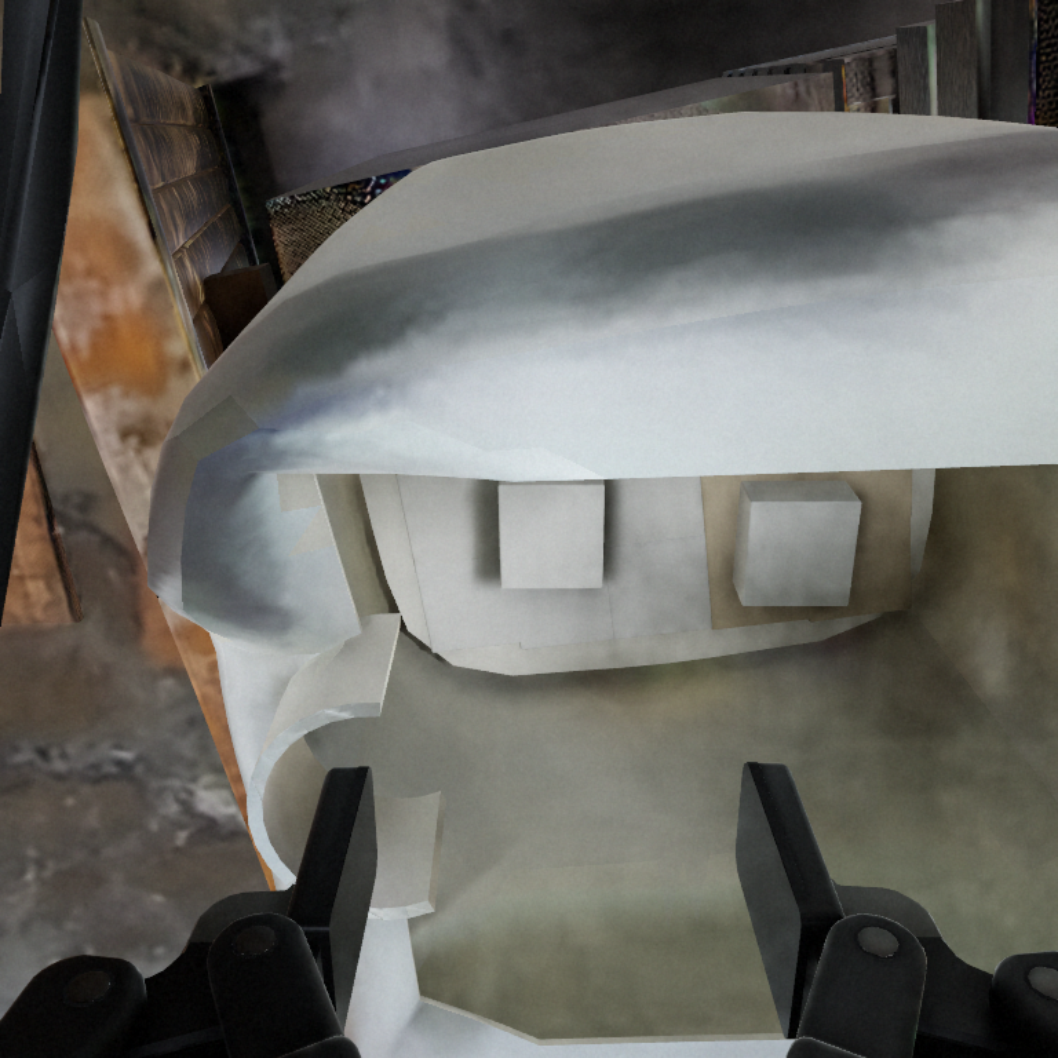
The real-world width of the white block at column 802, row 557 is close to 51 millimeters.
The white block at column 802, row 557 sits 431 millimeters from the camera.
